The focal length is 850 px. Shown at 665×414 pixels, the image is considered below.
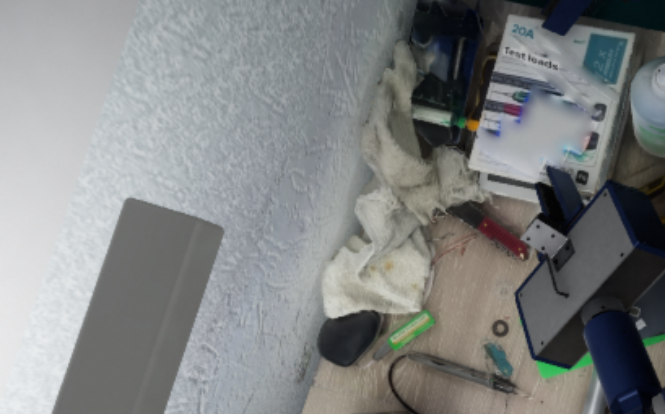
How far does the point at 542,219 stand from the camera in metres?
0.759

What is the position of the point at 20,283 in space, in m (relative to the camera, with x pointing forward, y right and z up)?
(0.538, -0.191, -0.047)

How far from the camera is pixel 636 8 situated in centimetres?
127.6

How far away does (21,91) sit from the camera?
50.2 centimetres

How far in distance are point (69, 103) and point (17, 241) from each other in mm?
90

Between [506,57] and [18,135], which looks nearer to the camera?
[18,135]

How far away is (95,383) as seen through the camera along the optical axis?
1.177ft

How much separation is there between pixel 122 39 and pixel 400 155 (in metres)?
0.400

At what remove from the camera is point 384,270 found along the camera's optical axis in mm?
953

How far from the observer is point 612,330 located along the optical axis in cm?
66.9

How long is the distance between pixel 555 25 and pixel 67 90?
1.726ft

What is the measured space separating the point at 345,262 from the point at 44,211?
1.501ft

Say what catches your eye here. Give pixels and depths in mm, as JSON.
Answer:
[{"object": "red handled knife", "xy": [506, 242], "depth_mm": 925}, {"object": "white cloth", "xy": [399, 280], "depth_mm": 948}]

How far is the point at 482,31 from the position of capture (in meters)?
0.968

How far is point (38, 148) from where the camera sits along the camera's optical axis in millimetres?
524

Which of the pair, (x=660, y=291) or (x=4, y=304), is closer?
(x=4, y=304)

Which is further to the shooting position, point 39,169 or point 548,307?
point 548,307

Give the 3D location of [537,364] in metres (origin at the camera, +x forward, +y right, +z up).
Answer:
(0.899, 0.220, -0.170)
